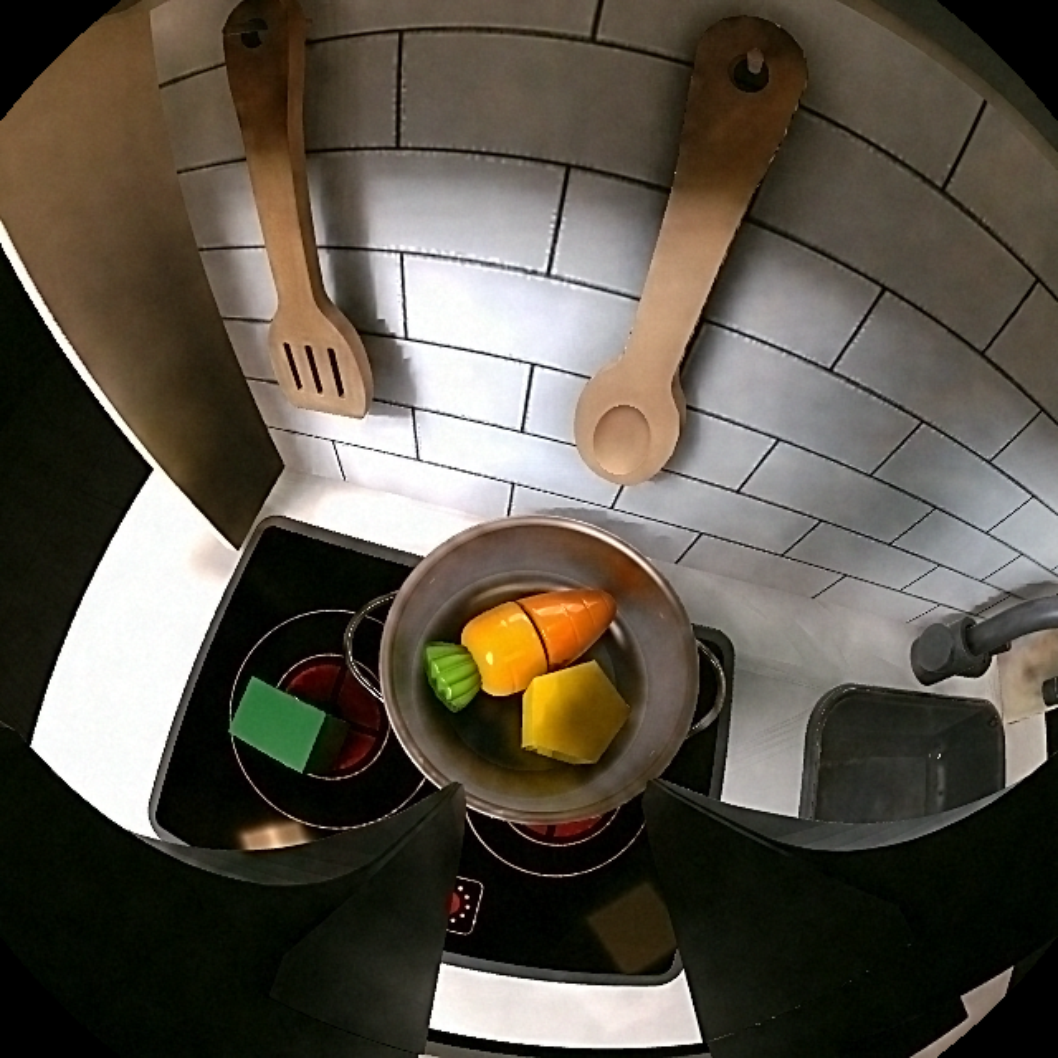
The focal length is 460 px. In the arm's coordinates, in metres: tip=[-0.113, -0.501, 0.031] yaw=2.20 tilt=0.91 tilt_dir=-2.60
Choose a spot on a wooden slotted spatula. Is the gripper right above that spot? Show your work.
Wooden slotted spatula: pixel (273, 81)
Going straight down, the gripper lands at: (522, 784)
Gap right in the image ≈ -0.083 m
Gap up in the image ≈ 0.132 m
Image right, in the arm's axes = (cos(yaw), sin(yaw)) = (cos(2.20), sin(2.20)) = (-0.589, 0.808)
Image up, in the arm's axes = (-sin(yaw), cos(yaw)) = (-0.808, -0.589)
Move = gap right × image right + gap up × image up = -0.083 × (-0.589, 0.808) + 0.132 × (-0.808, -0.589) = (-0.058, -0.145) m
Goal = tip + move = (-0.113, -0.501) + (-0.058, -0.145) = (-0.171, -0.646) m
Length of the move = √((-0.058)² + (-0.145)²) = 0.156 m
Lined up (within 0.02 m)? 0.156 ≥ 0.02, so no
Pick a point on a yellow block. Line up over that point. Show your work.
Yellow block: pixel (584, 698)
Going straight down, the gripper lands at: (522, 784)
Gap right in the image ≈ 0.019 m
Gap up in the image ≈ 0.034 m
Image right, in the arm's axes = (cos(yaw), sin(yaw)) = (cos(2.20), sin(2.20)) = (-0.589, 0.808)
Image up, in the arm's axes = (-sin(yaw), cos(yaw)) = (-0.808, -0.589)
Move = gap right × image right + gap up × image up = 0.019 × (-0.589, 0.808) + 0.034 × (-0.808, -0.589) = (-0.039, -0.005) m
Goal = tip + move = (-0.113, -0.501) + (-0.039, -0.005) = (-0.152, -0.506) m
Length of the move = √((-0.039)² + (-0.005)²) = 0.039 m
Already lined up (within 0.02 m)? 0.039 ≥ 0.02, so no
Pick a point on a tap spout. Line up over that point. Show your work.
Tap spout: pixel (1042, 617)
Going straight down, the gripper lands at: (522, 784)
Gap right in the image ≈ 0.287 m
Gap up in the image ≈ 0.032 m
Image right, in the arm's axes = (cos(yaw), sin(yaw)) = (cos(2.20), sin(2.20)) = (-0.589, 0.808)
Image up, in the arm's axes = (-sin(yaw), cos(yaw)) = (-0.808, -0.589)
Move = gap right × image right + gap up × image up = 0.287 × (-0.589, 0.808) + 0.032 × (-0.808, -0.589) = (-0.195, 0.213) m
Goal = tip + move = (-0.113, -0.501) + (-0.195, 0.213) = (-0.308, -0.288) m
Length of the move = √((-0.195)² + 0.213²) = 0.289 m
Already lined up (within 0.02 m)? 0.289 ≥ 0.02, so no
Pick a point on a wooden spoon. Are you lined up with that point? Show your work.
Wooden spoon: pixel (640, 435)
Going straight down, the gripper lands at: (522, 784)
Gap right in the image ≈ 0.028 m
Gap up in the image ≈ 0.108 m
Image right, in the arm's axes = (cos(yaw), sin(yaw)) = (cos(2.20), sin(2.20)) = (-0.589, 0.808)
Image up, in the arm's axes = (-sin(yaw), cos(yaw)) = (-0.808, -0.589)
Move = gap right × image right + gap up × image up = 0.028 × (-0.589, 0.808) + 0.108 × (-0.808, -0.589) = (-0.104, -0.041) m
Goal = tip + move = (-0.113, -0.501) + (-0.104, -0.041) = (-0.217, -0.542) m
Length of the move = √((-0.104)² + (-0.041)²) = 0.112 m
Lined up (within 0.02 m)? 0.112 ≥ 0.02, so no
